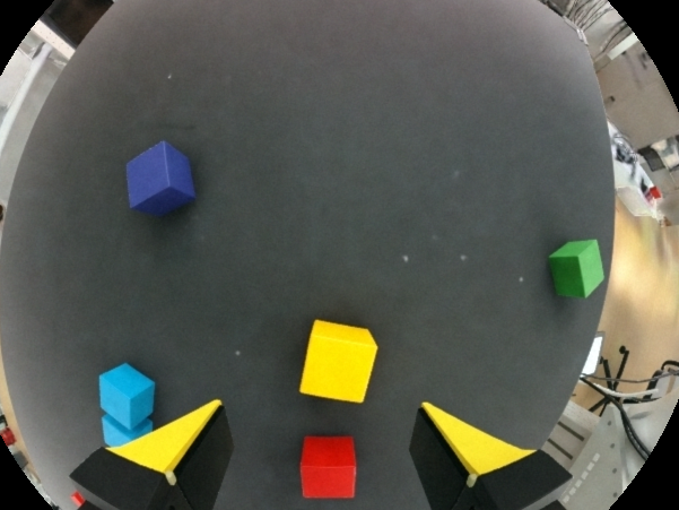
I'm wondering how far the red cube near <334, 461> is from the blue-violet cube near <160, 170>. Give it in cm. Somewhere around 18.3 cm.
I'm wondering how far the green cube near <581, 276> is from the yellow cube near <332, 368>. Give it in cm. Somewhere around 16.2 cm.
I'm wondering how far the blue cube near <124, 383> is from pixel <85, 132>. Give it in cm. Somewhere around 22.0 cm.
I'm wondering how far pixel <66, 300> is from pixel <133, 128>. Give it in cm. Somewhere around 15.8 cm.
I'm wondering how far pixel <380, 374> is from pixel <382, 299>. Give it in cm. Somewhere around 4.5 cm.
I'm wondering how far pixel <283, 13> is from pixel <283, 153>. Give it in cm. Somewhere around 14.1 cm.
